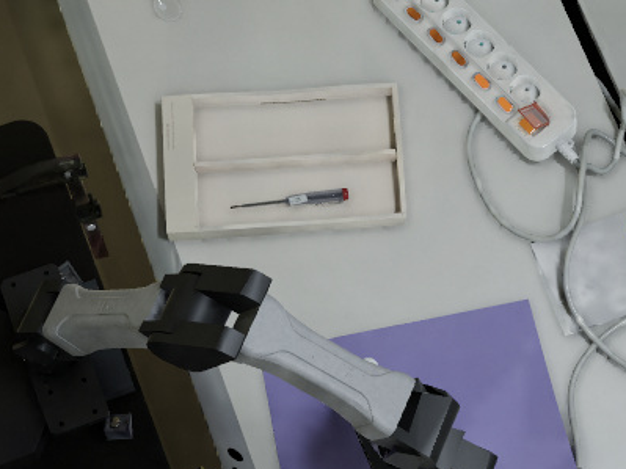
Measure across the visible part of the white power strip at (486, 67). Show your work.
Physical size: about 7.9 cm
Edge pixels: (462, 92), (509, 45)
Apparent size = sqrt((509 - 462)^2 + (92 - 45)^2) = 66 px
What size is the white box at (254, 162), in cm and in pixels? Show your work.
Physical size: about 28.4 cm
Edge pixels: (164, 168), (402, 154)
Apparent size = sqrt((402 - 164)^2 + (168 - 154)^2) = 238 px
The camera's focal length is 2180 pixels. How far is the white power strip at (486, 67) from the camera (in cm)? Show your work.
Distance = focal length * physical size / apparent size = 2180 * 7.9 / 66 = 260.9 cm
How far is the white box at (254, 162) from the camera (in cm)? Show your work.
Distance = focal length * physical size / apparent size = 2180 * 28.4 / 238 = 260.1 cm
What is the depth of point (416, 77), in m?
2.650
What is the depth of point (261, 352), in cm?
208.9
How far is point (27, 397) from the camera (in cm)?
245.2
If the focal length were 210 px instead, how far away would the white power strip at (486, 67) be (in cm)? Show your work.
Distance = focal length * physical size / apparent size = 210 * 7.9 / 66 = 25.1 cm
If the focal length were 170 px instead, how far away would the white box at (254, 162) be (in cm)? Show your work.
Distance = focal length * physical size / apparent size = 170 * 28.4 / 238 = 20.3 cm
